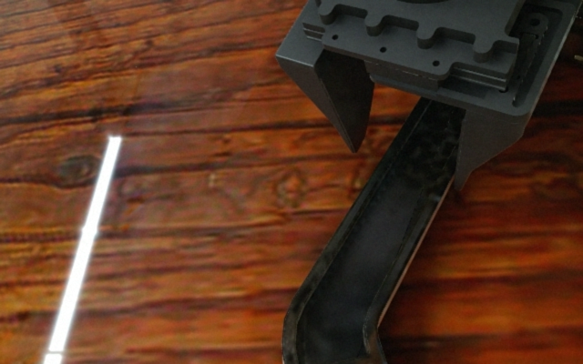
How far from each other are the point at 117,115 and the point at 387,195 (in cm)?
19.8

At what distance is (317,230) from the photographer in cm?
26.9

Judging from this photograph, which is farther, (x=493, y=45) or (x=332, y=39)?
(x=332, y=39)

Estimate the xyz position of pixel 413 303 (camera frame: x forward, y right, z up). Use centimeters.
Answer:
(23.8, 5.7, -5.7)

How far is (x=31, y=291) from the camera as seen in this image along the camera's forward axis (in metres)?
0.280

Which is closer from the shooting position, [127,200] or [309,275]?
[309,275]

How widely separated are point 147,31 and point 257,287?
9.26 inches

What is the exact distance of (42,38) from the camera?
0.413m

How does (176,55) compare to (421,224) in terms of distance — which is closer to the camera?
(421,224)

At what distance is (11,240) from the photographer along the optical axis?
0.303 meters

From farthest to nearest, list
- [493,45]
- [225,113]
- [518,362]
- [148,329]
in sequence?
[225,113], [148,329], [518,362], [493,45]

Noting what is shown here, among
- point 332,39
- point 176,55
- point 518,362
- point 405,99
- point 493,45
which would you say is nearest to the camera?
point 493,45

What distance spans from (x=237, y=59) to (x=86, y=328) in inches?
7.75

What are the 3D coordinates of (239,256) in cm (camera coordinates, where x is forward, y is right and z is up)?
(26.9, -2.7, -3.9)

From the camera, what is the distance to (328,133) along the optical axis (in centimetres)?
30.4

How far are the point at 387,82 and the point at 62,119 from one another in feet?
0.825

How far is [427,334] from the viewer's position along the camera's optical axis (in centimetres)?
23.0

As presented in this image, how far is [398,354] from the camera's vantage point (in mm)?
227

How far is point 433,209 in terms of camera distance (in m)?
0.236

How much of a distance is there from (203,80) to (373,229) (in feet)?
0.568

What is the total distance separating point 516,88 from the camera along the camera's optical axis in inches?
6.96

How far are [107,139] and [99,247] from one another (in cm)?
8.1

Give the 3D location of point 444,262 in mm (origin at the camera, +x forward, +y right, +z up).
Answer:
(247, 74, -39)
